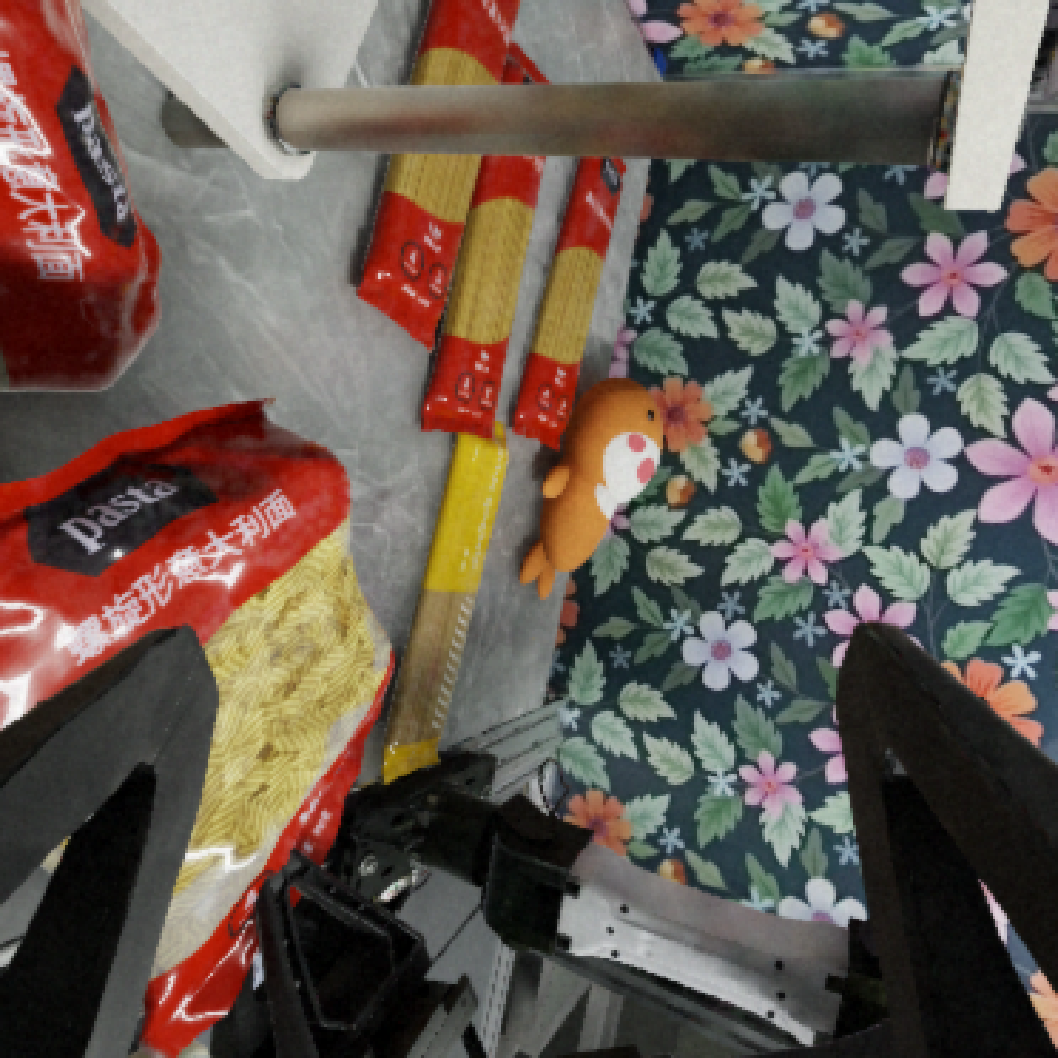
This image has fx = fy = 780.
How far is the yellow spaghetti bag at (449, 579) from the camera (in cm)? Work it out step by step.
True size ≈ 27.7 cm
Edges: (405, 772), (482, 438)
Size in pixels = √((482 − 405)² + (772 − 438)²) = 343 px
Distance from the camera = focal length × true size ÷ size in pixels = 780 × 27.7 ÷ 343 = 63.0 cm
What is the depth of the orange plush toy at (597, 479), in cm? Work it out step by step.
True size ≈ 20.1 cm
Edges: (560, 571), (637, 384)
Size in pixels = √((637 − 560)² + (571 − 384)²) = 202 px
Distance from the camera = focal length × true size ÷ size in pixels = 780 × 20.1 ÷ 202 = 77.6 cm
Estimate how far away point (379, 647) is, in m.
0.343
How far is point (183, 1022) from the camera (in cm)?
27.7
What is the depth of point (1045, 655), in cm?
76.1
